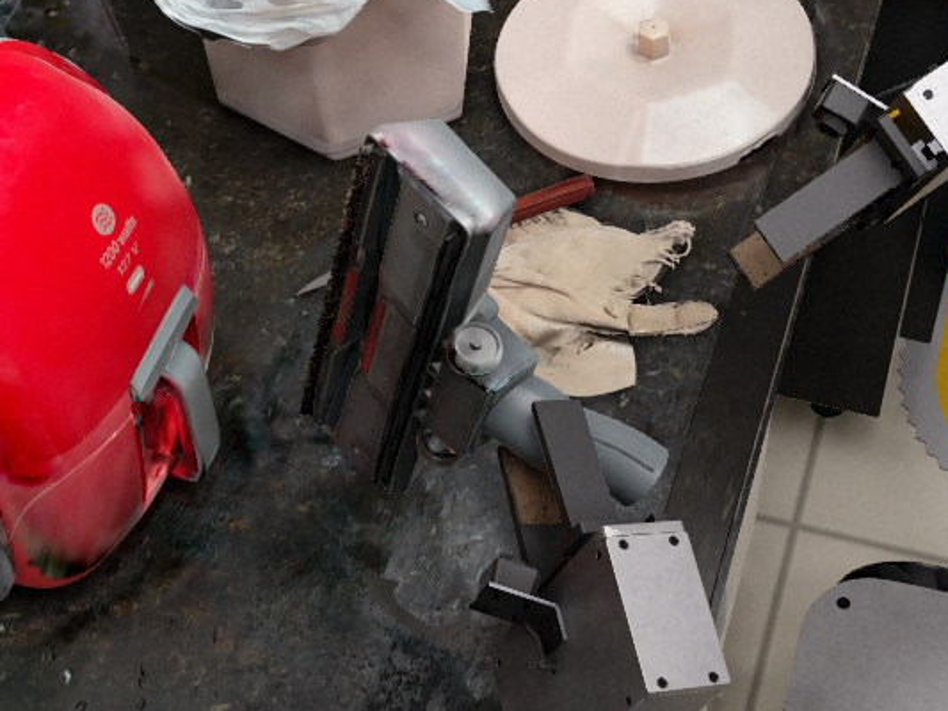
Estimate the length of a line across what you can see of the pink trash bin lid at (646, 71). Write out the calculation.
Physical size ≈ 22.2 cm
Edge pixels: (494, 71), (816, 71)
Size in pixels = 816 - 494 = 322 px
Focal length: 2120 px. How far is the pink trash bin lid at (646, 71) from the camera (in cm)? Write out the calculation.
Distance from the camera = focal length × physical size / size in pixels = 2120 × 22.2 / 322 = 146.2 cm
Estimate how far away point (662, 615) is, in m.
0.96
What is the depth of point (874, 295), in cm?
212.7
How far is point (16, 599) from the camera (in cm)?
121.5
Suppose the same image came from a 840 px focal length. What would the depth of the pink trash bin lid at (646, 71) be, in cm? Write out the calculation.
Distance from the camera = focal length × physical size / size in pixels = 840 × 22.2 / 322 = 57.9 cm
